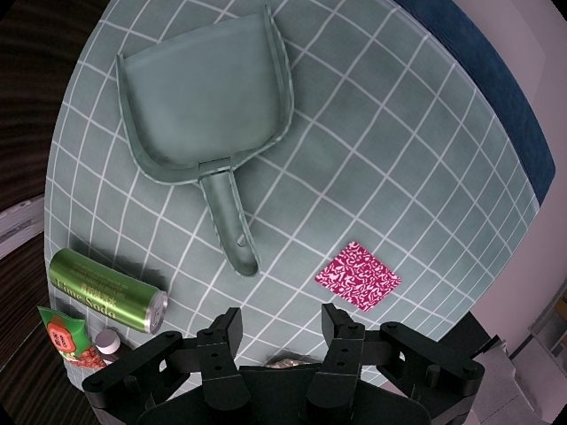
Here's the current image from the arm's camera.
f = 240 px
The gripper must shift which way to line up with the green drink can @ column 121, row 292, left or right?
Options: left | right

left

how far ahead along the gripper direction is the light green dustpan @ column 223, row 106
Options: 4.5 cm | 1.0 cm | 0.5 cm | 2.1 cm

2.1 cm

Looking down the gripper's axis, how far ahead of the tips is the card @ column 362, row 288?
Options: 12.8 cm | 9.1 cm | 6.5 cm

9.1 cm

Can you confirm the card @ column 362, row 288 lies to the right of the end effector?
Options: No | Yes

Yes

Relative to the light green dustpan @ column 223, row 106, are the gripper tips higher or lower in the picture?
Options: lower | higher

lower

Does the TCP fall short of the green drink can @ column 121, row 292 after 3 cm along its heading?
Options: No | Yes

Yes

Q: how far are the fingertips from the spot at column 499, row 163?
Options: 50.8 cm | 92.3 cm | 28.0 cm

28.0 cm

